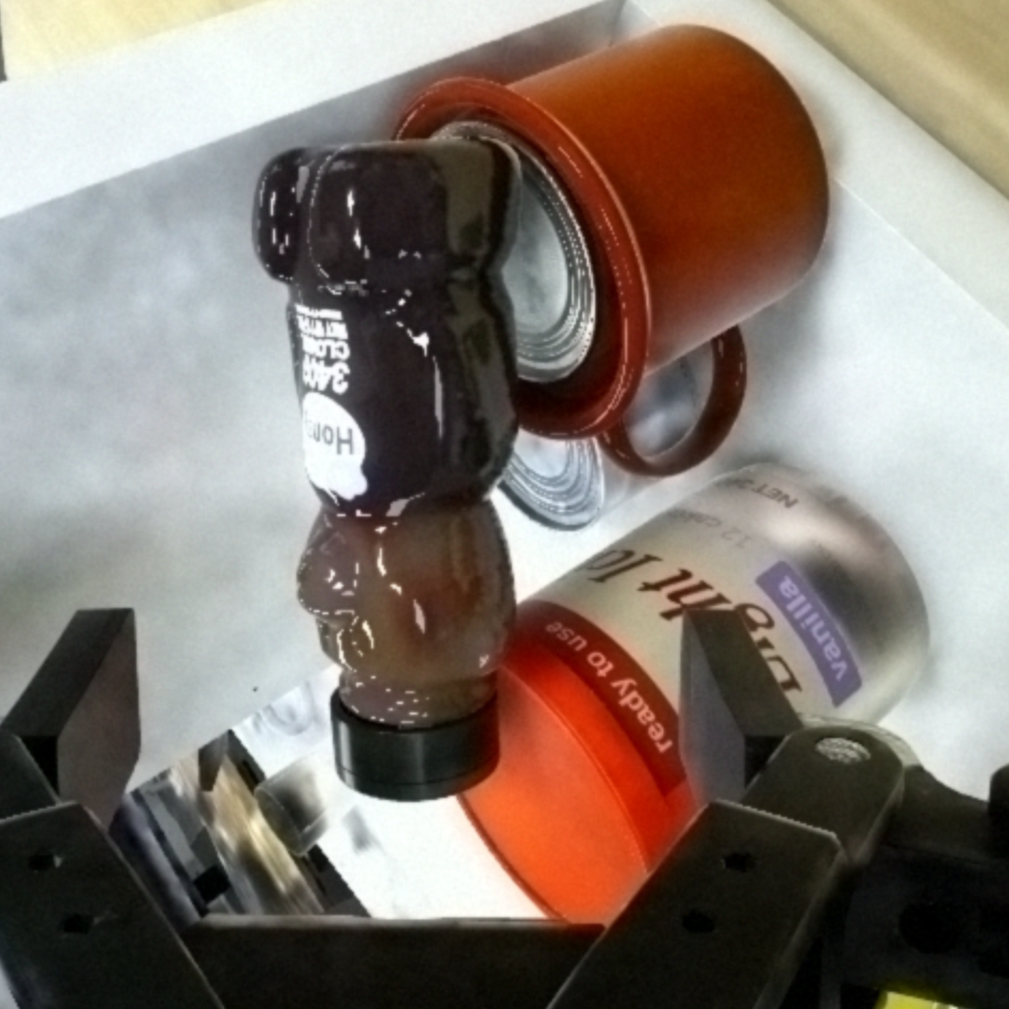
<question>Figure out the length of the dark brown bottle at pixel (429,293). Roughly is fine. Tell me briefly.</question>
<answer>I'd put the dark brown bottle at pixel (429,293) at 5 in.</answer>
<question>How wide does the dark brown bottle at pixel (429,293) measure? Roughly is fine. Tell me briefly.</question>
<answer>Probably around 2 in.</answer>
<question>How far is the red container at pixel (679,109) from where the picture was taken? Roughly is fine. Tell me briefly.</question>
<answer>Depth: 12 in.</answer>
